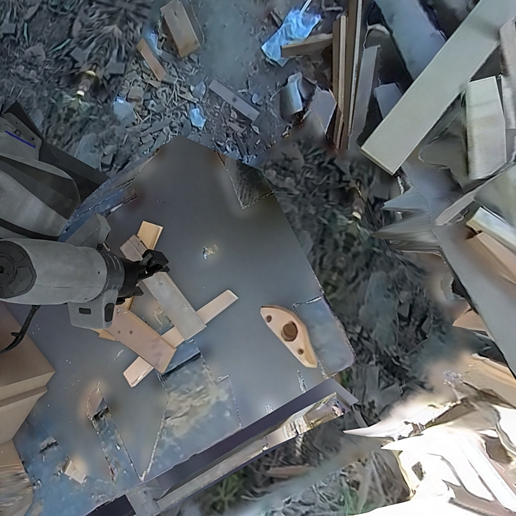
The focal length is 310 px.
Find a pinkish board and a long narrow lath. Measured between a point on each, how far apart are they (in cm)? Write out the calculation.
Pinkish board: pixel (122, 324), depth ≈ 71.7 cm
Long narrow lath: pixel (228, 298), depth ≈ 68.6 cm
Gap across the image ≈ 25.5 cm
Depth gap = 71.7 - 68.6 = 3.1 cm
Straight-line distance = √(gap across the image² + depth gap²) = √(25.5² + 3.1²) = 25.7 cm
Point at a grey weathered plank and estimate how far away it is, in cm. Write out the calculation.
Location: (161, 291)
Edge pixels: (163, 310), (184, 296)
Apparent size = √((184 - 163)² + (310 - 296)²) = 25 px
Actual size ≈ 5.3 cm
Depth = focal length × actual size / apparent size = 310 × 5.3 / 25 = 65.7 cm
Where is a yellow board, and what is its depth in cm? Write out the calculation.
Location: (148, 234)
Edge pixels: (144, 243), (153, 224)
Apparent size = √((153 - 144)² + (243 - 224)²) = 21 px
Actual size ≈ 5.1 cm
Depth = focal length × actual size / apparent size = 310 × 5.1 / 21 = 75.3 cm
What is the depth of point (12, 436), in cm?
76.4
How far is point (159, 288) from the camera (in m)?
0.700
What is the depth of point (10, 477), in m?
0.722
